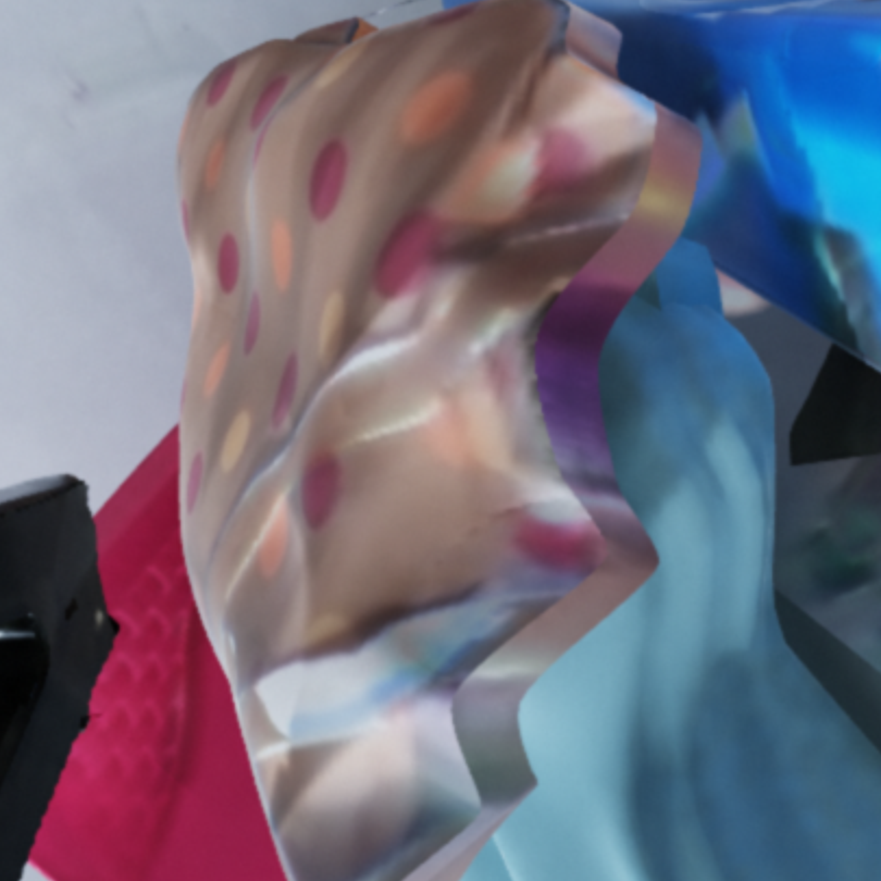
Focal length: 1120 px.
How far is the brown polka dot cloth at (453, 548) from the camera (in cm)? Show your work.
True size ≈ 10.9 cm
Endpoints: (444, 11), (460, 878)
Size in pixels = sqrt((460 - 444)^2 + (878 - 11)^2) = 867 px
Depth = focal length * true size / size in pixels = 1120 * 10.9 / 867 = 14.1 cm
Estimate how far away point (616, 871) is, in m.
0.154
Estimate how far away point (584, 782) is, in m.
0.164
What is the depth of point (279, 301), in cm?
17.2
